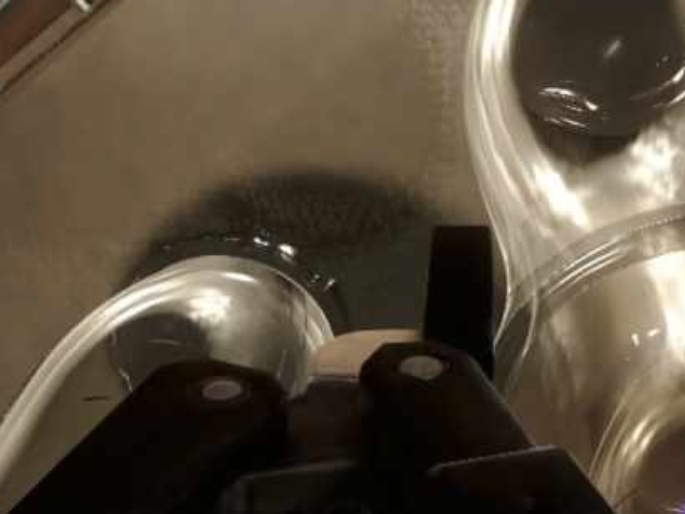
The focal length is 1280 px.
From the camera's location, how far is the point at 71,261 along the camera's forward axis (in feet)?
1.155

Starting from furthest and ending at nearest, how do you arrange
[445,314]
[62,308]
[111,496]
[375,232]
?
[62,308], [375,232], [445,314], [111,496]

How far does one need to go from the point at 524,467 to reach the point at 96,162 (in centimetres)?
25.5

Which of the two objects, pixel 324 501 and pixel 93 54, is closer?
pixel 324 501

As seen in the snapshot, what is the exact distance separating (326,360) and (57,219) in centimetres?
22.6

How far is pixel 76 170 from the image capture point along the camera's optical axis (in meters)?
0.339

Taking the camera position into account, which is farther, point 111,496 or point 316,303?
point 316,303

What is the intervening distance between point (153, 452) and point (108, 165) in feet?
0.778

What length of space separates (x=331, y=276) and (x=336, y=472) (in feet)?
0.748

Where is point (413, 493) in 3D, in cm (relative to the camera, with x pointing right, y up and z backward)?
(0.6, -2.0, -10.5)

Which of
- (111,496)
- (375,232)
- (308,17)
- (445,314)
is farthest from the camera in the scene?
(375,232)

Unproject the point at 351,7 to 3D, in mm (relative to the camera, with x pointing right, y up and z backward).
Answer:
(2, 60, -310)

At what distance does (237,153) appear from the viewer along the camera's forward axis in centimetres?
33.1

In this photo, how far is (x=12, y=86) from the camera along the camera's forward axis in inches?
13.04

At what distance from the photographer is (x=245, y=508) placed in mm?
116

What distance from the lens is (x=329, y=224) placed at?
337mm

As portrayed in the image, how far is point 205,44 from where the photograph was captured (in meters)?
0.319

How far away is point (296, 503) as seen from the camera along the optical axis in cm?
11.7

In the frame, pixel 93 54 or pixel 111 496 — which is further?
pixel 93 54

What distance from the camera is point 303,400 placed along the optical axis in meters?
0.126

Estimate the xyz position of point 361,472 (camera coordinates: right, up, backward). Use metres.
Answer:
(0.002, -0.020, -0.118)

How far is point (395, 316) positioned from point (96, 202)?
8.5cm

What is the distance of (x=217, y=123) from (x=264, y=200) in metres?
0.024
